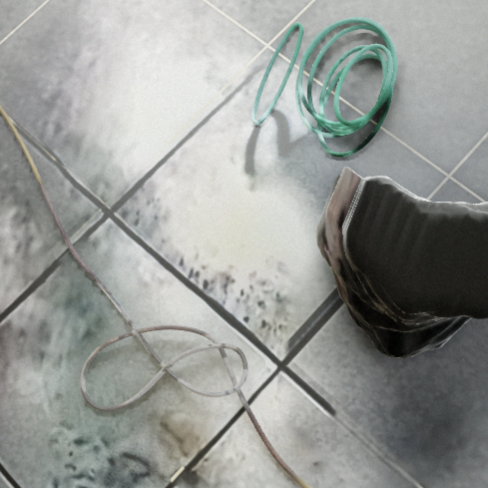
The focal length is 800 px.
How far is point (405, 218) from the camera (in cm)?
113.4
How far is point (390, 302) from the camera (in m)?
1.061
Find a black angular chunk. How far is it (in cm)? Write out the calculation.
Location: (409, 239)
Edges: (416, 355), (437, 201)
Span in pixels = sqrt((437 - 416)^2 + (355 - 201)^2) = 155 px
True span: about 22.6 cm
Depth = focal length * true span / span in pixels = 800 * 22.6 / 155 = 116.6 cm
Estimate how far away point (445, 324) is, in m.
1.176
